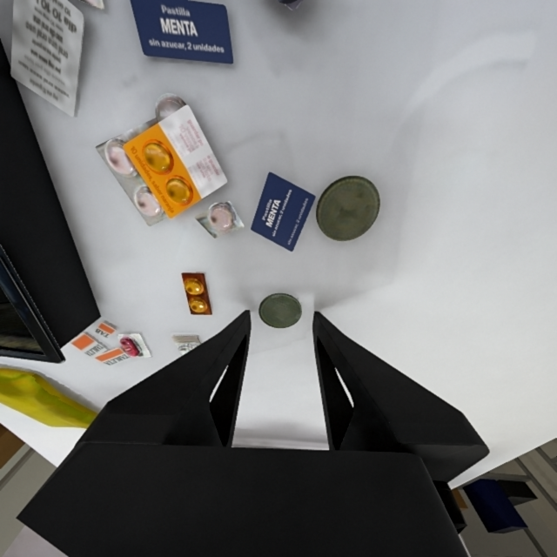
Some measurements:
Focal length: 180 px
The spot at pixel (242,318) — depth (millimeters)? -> 97mm.
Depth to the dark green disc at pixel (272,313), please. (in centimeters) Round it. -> 12cm.
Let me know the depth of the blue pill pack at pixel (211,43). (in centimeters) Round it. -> 6cm.
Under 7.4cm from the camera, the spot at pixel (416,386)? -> Yep.
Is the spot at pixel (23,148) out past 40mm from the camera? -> Yep.
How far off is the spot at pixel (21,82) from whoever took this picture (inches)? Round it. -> 3in.
